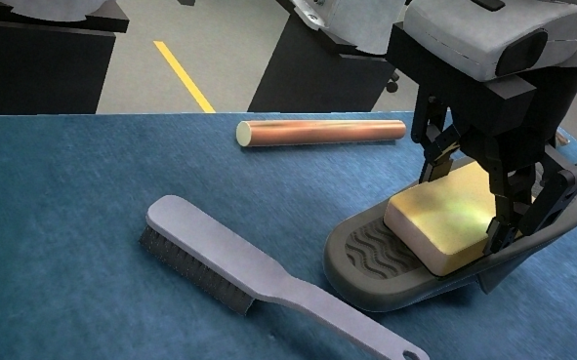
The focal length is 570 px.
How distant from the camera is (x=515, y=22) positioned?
11.55 inches

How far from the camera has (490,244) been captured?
43.2 cm

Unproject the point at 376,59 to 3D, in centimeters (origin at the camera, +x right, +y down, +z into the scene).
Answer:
(14.1, -19.4, 91.1)

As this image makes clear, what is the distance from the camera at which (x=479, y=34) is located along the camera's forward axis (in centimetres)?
29.2

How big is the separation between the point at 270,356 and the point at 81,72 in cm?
40.5

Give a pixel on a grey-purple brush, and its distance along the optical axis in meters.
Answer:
(218, 270), 0.369 meters

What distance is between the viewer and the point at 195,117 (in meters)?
0.549

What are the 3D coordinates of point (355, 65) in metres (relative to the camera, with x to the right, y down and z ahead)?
(0.105, -0.178, 0.886)

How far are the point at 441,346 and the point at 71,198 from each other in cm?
29.8

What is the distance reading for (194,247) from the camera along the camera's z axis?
37.2 cm

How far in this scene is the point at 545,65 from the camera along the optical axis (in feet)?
1.028

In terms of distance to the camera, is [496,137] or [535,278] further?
[535,278]

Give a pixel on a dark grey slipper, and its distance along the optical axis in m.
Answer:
(360, 263), 0.431 m

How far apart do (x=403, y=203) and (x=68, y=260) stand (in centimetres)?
24.7

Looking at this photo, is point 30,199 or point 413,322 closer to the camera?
point 30,199

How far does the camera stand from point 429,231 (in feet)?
1.393

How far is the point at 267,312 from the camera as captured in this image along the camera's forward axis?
1.295 feet

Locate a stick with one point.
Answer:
[391, 132]

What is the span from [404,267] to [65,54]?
1.349 ft

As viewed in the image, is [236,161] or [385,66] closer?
[236,161]
